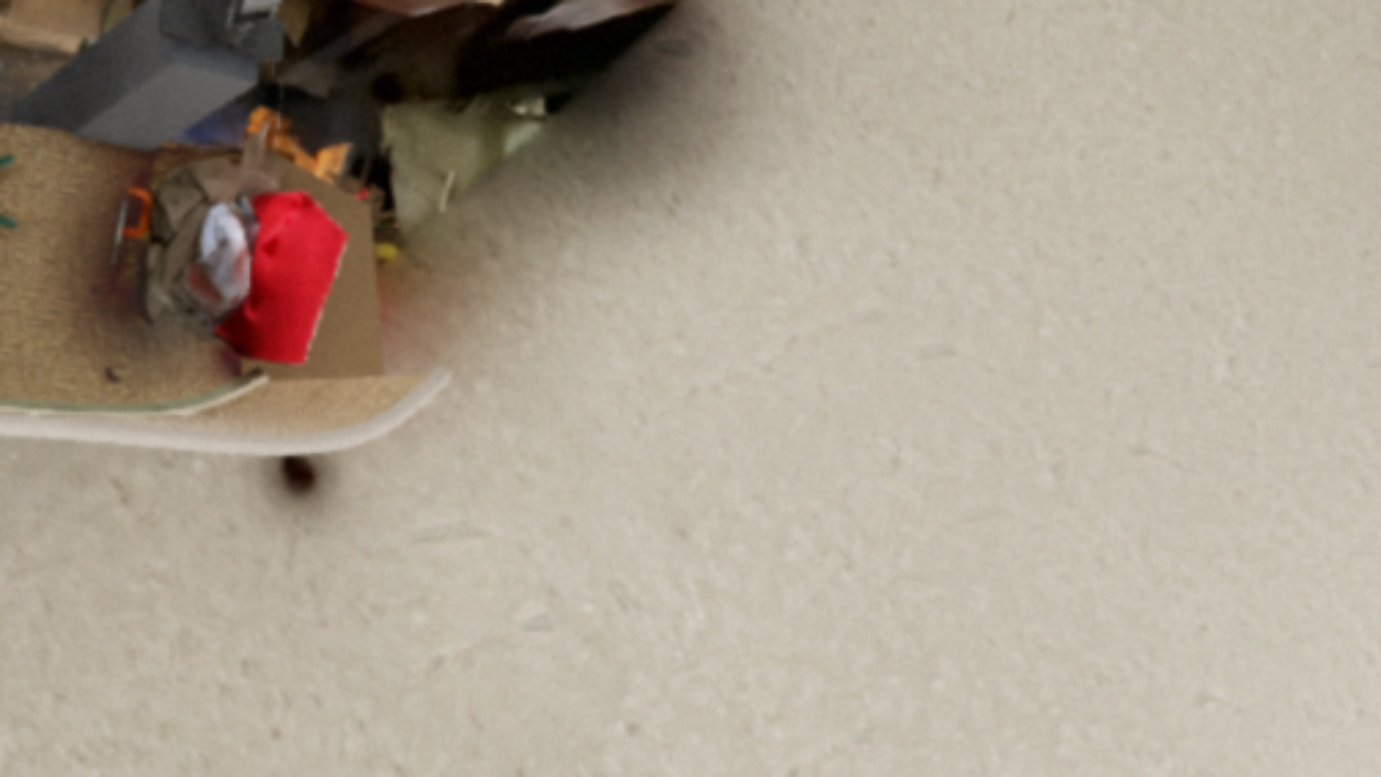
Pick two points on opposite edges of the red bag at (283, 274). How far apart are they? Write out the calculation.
Real span ≈ 30.7 cm
Opposite edges: (259, 359), (307, 195)
Apparent span = √((307 − 259)² + (359 − 195)²) = 171 px
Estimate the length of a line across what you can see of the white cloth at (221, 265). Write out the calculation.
Real span ≈ 15.4 cm
Opposite edges: (205, 307), (238, 225)
Apparent span = √((238 − 205)² + (307 − 225)²) = 88 px
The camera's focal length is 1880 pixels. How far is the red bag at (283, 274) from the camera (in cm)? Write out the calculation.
Distance = focal length × real span ÷ apparent span = 1880 × 30.7 ÷ 171 = 337.5 cm
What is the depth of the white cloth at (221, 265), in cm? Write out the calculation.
Distance = focal length × real span ÷ apparent span = 1880 × 15.4 ÷ 88 = 329.0 cm
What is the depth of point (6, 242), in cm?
306.2
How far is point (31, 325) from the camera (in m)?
3.062
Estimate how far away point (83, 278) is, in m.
3.125
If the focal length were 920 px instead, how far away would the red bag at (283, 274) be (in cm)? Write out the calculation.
Distance = focal length × real span ÷ apparent span = 920 × 30.7 ÷ 171 = 165.2 cm
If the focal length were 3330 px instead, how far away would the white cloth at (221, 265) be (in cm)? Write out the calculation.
Distance = focal length × real span ÷ apparent span = 3330 × 15.4 ÷ 88 = 582.8 cm
